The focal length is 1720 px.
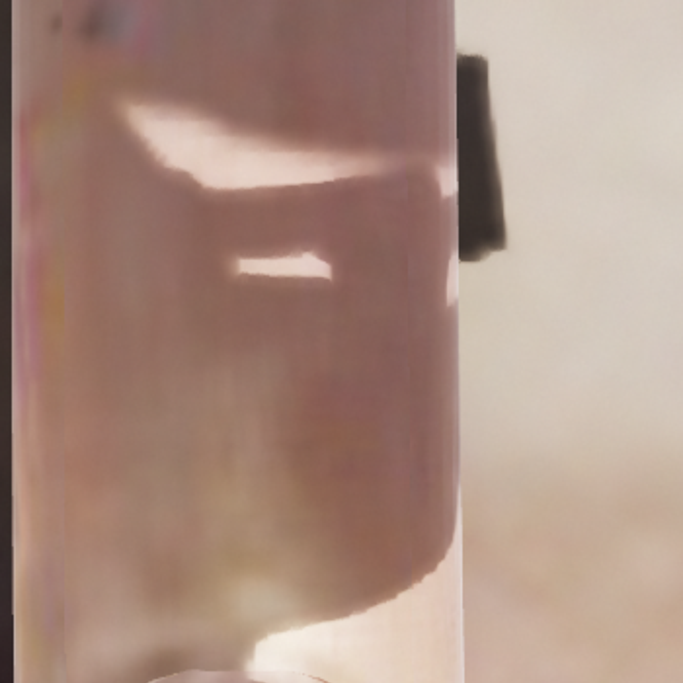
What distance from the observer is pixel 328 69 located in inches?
5.84

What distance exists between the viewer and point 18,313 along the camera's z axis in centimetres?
15.8

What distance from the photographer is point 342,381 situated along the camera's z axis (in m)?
0.15

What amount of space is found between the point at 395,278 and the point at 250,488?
23mm

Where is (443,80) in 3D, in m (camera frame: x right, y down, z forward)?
(0.009, -0.024, 0.160)

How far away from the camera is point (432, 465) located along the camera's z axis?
15.5cm

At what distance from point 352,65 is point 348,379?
0.03 meters

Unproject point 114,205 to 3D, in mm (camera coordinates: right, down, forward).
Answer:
(-20, -12, 148)

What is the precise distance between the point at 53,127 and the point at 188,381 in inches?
1.06

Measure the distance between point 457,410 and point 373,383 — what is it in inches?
0.60

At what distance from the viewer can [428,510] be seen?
0.15 meters

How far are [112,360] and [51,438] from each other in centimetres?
1.0

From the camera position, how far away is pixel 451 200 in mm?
161

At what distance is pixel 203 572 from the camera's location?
0.14 metres

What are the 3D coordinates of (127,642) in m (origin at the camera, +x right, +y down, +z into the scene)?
(-0.018, 0.026, 0.146)

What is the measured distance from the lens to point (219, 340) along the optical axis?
0.14m

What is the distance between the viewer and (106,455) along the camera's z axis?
0.15 metres
